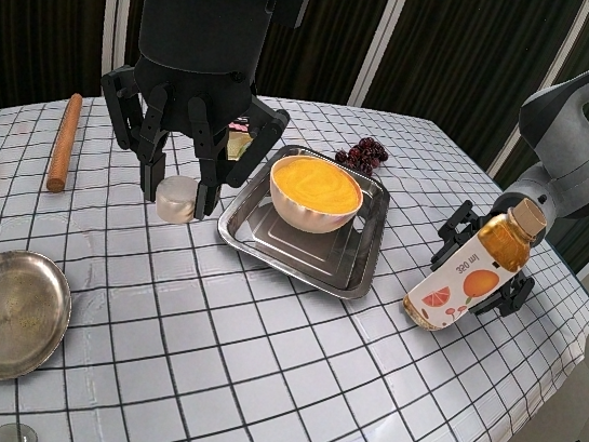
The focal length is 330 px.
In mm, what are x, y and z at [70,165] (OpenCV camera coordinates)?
(-302, -77, 376)

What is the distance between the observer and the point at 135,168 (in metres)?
0.41

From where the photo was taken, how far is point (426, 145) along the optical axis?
0.76 m

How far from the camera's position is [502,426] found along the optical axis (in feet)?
0.91

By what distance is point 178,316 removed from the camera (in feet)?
0.94

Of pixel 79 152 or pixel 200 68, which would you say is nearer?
pixel 200 68

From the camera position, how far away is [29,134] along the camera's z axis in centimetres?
39.5

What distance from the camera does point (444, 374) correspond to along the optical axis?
315 mm

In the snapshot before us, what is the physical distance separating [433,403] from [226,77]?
343 millimetres

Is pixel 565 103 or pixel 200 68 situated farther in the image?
pixel 565 103

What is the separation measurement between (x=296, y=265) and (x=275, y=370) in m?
0.13

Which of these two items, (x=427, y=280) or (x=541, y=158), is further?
(x=541, y=158)

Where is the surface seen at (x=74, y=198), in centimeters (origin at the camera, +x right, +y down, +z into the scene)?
(-26.7, -2.9, 34.2)

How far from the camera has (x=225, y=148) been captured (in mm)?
231

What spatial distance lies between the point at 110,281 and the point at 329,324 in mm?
222

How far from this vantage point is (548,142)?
339 mm

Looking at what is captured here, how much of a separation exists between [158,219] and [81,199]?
105mm
